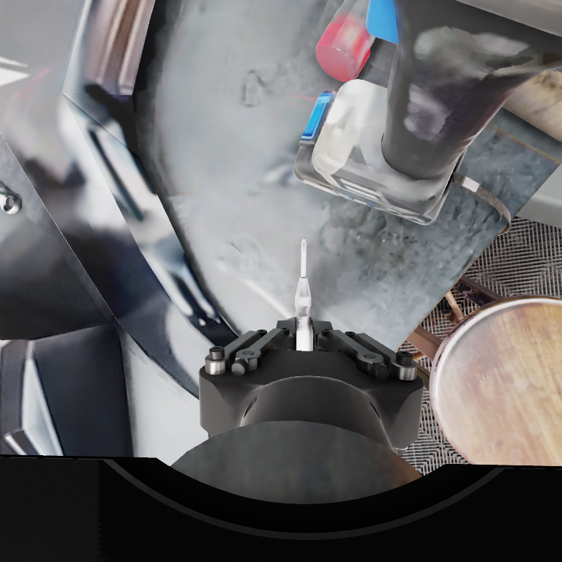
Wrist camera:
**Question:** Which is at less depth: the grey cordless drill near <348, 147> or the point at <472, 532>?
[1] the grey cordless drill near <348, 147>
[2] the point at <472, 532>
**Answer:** 2

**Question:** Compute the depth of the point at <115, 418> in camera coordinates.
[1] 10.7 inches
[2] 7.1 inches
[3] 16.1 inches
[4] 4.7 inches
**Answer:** 1

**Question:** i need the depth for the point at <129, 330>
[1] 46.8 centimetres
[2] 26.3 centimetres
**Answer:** 2

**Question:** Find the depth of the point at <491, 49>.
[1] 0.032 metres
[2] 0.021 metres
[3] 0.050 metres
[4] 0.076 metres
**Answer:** 4

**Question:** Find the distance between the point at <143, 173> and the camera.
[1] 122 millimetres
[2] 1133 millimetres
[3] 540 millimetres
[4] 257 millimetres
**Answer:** 4

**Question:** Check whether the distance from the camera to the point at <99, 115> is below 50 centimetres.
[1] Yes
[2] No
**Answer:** 1

